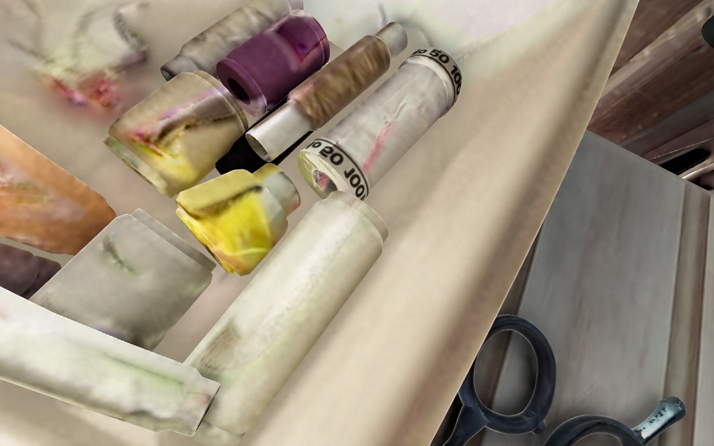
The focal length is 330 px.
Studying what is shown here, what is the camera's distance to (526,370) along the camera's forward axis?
8.9 centimetres

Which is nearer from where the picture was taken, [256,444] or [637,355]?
[256,444]

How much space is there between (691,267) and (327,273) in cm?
12.4

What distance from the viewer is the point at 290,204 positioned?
76 mm

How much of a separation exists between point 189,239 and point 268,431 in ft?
0.161

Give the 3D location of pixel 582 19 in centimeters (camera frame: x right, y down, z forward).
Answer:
(4.0, -3.6, 5.7)

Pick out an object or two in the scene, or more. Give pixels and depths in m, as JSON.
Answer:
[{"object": "slender pale thread spool", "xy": [88, 352], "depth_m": 0.046}, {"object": "large white thread spool", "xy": [432, 93], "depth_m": 0.086}, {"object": "brown thread spool", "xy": [330, 93], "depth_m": 0.079}, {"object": "cream thread spool", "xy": [259, 331], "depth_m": 0.061}, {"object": "yellow thread spool", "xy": [236, 205], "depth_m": 0.066}]

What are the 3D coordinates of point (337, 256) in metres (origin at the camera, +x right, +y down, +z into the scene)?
(-0.004, 0.007, 0.068)

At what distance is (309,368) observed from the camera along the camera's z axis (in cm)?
6.8

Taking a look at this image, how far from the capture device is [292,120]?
0.249 feet

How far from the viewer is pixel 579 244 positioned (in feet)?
0.340

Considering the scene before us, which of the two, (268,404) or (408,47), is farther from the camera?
(408,47)

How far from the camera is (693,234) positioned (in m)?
0.112

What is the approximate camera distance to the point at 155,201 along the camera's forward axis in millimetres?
85

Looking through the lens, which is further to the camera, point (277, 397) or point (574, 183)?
point (574, 183)

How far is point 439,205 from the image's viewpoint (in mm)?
68

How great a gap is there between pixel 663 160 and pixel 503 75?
0.780 metres

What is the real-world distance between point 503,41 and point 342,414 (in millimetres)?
84
